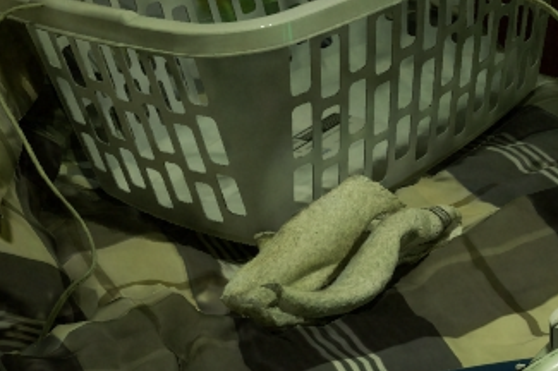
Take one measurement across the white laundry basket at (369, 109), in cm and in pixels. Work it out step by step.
Real size ≈ 46.4 cm
Edges: (37, 51), (482, 132)
Apparent size = √((482 - 37)² + (132 - 51)²) = 452 px
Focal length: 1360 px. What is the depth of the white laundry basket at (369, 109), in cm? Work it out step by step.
Distance = focal length × real size / apparent size = 1360 × 46.4 / 452 = 139.6 cm
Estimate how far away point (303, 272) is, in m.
1.151
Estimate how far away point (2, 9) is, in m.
1.266
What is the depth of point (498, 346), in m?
1.100
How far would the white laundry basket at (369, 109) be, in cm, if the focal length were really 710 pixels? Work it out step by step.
Distance = focal length × real size / apparent size = 710 × 46.4 / 452 = 72.9 cm
